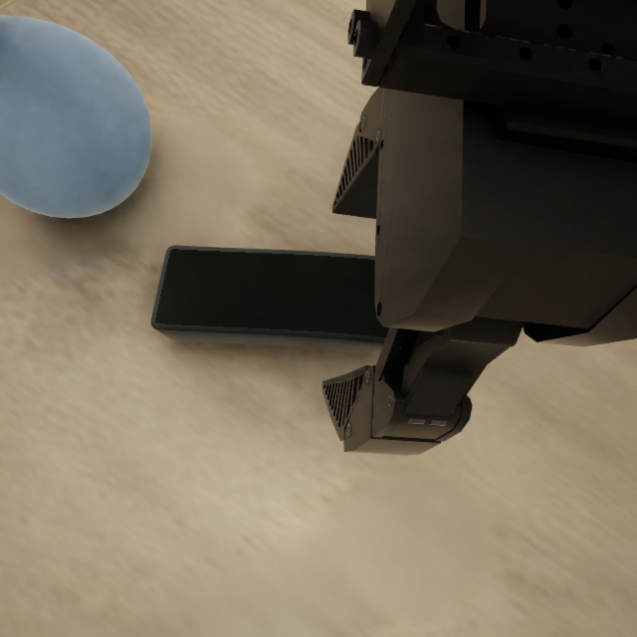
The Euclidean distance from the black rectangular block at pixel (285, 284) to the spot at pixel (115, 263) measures 0.103 metres.
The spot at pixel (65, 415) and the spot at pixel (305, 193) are 0.172 metres apart.
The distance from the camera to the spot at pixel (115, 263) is 0.336 metres.
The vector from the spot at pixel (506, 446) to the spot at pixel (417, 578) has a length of 0.077 metres.
